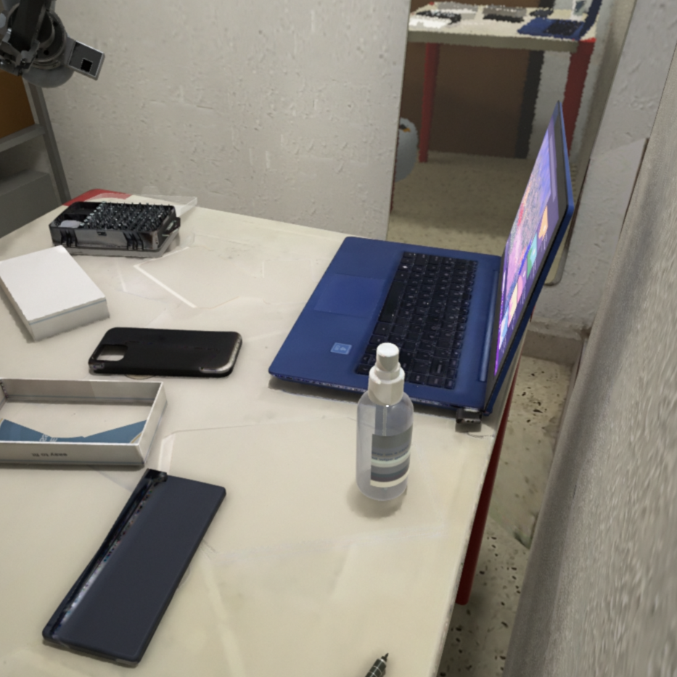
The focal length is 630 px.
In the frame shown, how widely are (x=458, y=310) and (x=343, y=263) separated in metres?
0.180

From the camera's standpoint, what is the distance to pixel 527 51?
152.2 centimetres

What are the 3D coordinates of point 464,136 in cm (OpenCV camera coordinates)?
(33.7, -54.1, 168.7)

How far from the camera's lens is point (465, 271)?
2.777 ft

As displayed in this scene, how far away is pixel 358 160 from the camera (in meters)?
1.837

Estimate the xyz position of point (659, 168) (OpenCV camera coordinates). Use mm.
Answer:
(322, -170, 628)

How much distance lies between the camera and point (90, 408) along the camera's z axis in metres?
0.641

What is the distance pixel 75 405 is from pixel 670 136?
0.640 m

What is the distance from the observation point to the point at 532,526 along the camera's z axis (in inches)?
56.72

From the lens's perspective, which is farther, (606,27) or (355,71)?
(355,71)

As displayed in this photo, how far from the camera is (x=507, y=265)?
30.46 inches

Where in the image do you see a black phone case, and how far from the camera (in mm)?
[165, 344], 707 mm

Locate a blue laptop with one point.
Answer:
[467, 352]

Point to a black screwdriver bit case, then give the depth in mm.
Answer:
(144, 212), 934 mm

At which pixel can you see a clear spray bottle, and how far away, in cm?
[373,478], 52.2 cm

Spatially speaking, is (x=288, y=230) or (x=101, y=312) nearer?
(x=101, y=312)

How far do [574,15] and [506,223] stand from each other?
538 millimetres

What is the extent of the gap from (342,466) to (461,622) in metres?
0.850

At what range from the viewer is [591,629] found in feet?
1.049

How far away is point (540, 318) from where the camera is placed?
190.2cm
